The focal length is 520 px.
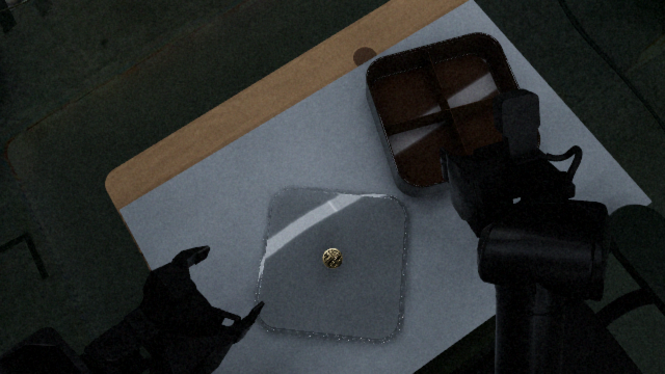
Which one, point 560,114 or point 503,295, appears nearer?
point 503,295

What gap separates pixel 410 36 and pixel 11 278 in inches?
51.52

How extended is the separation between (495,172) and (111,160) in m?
1.30

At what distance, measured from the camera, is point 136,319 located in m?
0.59

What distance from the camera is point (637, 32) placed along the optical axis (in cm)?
168.3

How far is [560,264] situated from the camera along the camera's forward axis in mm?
531

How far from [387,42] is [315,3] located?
0.80 meters

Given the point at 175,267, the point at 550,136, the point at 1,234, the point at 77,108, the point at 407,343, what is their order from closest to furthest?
the point at 175,267
the point at 407,343
the point at 550,136
the point at 1,234
the point at 77,108

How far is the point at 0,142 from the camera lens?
1636 mm

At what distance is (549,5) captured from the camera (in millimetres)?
1725

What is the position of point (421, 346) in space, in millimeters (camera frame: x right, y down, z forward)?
(145, 261, 850)

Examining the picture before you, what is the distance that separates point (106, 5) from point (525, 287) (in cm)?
172.9

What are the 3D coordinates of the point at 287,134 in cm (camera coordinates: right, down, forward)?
(-8.4, -9.8, 97.2)

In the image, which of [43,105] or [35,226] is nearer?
[35,226]

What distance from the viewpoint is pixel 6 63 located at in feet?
5.65

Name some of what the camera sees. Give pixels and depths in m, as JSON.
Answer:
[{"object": "clear square lid", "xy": [346, 241], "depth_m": 0.895}]

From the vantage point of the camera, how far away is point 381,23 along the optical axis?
1.06m

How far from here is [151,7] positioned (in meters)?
1.77
